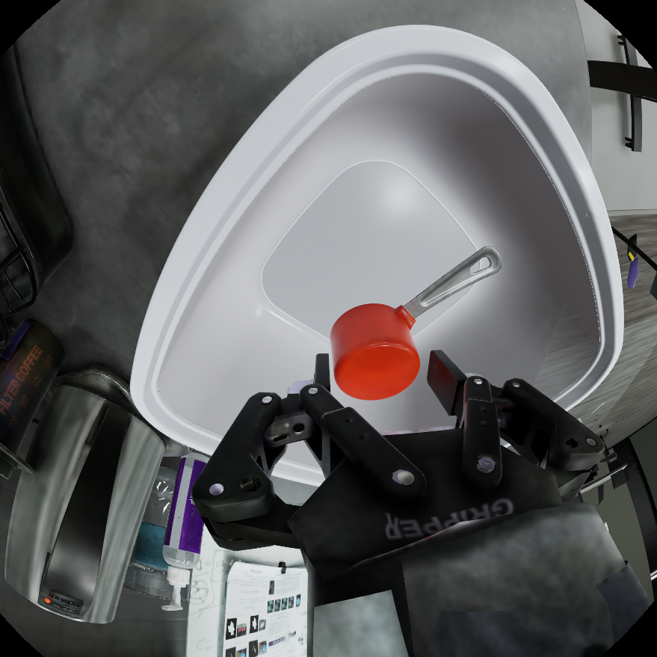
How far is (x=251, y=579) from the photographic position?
2.499 ft

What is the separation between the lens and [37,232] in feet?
0.315

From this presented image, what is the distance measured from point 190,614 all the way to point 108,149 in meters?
0.978

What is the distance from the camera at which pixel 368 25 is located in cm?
7.6

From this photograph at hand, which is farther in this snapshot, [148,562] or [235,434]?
[148,562]

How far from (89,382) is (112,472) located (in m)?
0.108

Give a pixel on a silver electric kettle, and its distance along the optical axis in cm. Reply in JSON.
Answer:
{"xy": [102, 500], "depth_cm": 12.4}

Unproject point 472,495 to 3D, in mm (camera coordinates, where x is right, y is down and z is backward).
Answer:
(40, 45, -65)

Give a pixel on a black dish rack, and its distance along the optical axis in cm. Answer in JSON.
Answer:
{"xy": [1, 318], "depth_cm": 7.5}

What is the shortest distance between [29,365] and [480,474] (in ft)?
1.006

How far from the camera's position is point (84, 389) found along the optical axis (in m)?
0.207

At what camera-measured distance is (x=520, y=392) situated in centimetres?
10.7

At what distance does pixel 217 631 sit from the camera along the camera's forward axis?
1.640ft

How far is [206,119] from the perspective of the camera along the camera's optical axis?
10.3 centimetres

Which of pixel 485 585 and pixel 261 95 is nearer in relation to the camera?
pixel 485 585

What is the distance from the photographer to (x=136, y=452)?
0.220 meters

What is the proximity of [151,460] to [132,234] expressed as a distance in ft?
0.737

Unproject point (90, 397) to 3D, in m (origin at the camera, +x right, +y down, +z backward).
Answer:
(-0.224, 0.063, -0.207)

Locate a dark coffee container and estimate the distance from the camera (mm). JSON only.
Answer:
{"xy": [3, 389], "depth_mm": 123}
